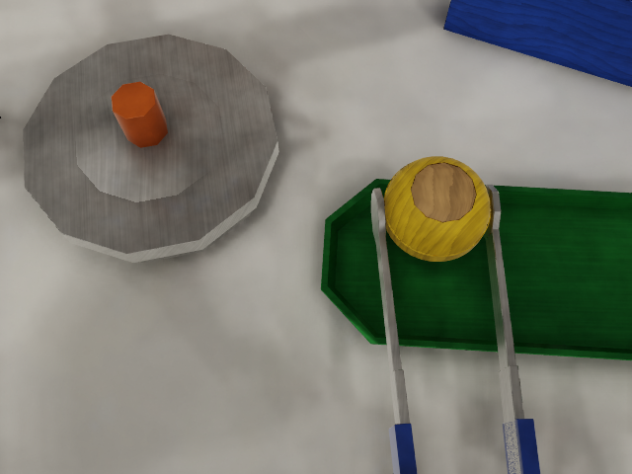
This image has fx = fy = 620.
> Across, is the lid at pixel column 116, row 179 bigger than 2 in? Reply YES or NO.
YES
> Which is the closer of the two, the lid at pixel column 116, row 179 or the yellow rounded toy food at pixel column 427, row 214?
I'd say the yellow rounded toy food.
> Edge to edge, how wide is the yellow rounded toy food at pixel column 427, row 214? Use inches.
About 1.3 in, judging by the image.
